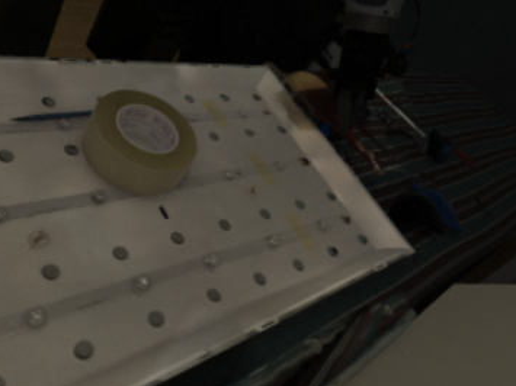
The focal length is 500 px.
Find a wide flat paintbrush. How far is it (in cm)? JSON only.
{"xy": [314, 103], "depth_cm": 81.3}
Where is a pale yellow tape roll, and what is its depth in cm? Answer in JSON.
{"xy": [128, 108], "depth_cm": 61.3}
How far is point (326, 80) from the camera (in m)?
1.091
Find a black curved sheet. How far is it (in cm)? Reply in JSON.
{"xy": [404, 208], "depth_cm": 81.5}
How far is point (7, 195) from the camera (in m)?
0.500
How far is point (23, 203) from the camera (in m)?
0.501
